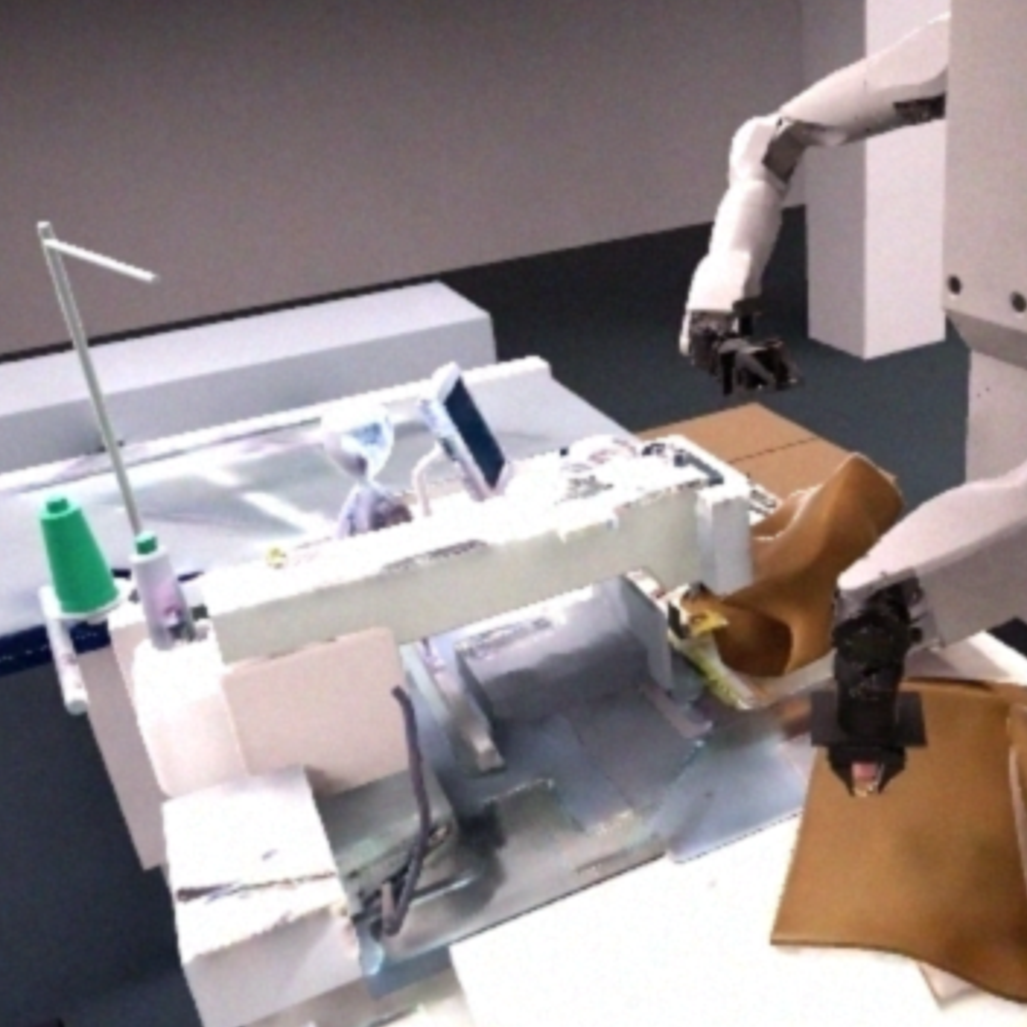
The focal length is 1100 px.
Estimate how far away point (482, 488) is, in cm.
166.9
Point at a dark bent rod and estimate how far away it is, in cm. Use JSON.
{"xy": [389, 926], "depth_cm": 101.4}
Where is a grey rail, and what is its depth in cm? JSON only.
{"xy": [465, 730], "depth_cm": 122.4}
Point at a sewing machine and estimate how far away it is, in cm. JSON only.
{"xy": [319, 690], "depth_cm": 116.2}
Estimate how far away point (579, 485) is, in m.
1.288
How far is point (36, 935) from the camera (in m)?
2.210
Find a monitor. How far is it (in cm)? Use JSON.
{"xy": [479, 479], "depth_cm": 166.3}
